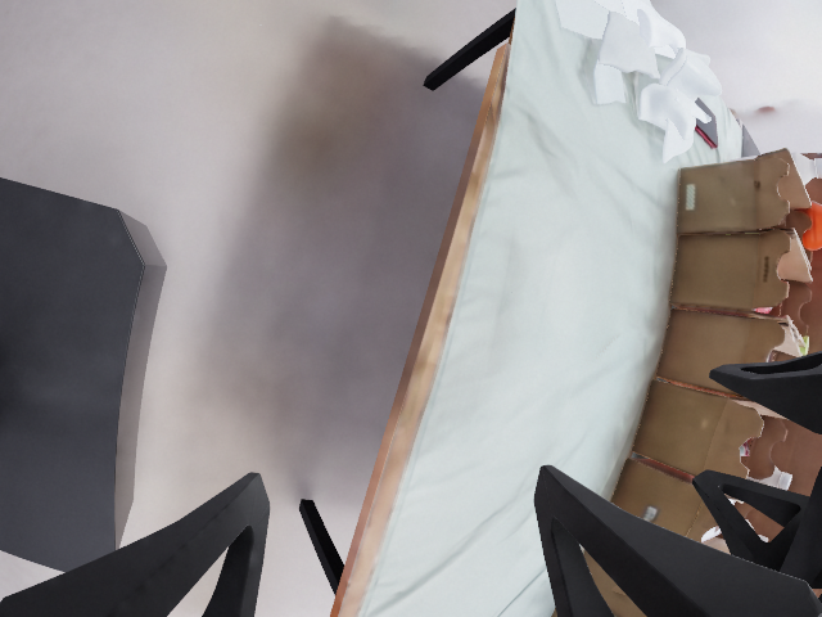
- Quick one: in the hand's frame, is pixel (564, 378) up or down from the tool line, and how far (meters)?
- down: 0.15 m
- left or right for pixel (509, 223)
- right
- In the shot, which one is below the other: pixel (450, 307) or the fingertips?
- the fingertips
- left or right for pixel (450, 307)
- right
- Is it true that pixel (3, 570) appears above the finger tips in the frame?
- no
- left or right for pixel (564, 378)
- right
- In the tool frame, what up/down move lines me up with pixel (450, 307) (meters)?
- down: 0.05 m
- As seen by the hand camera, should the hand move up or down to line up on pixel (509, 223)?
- up
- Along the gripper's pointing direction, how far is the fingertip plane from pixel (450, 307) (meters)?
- 0.27 m
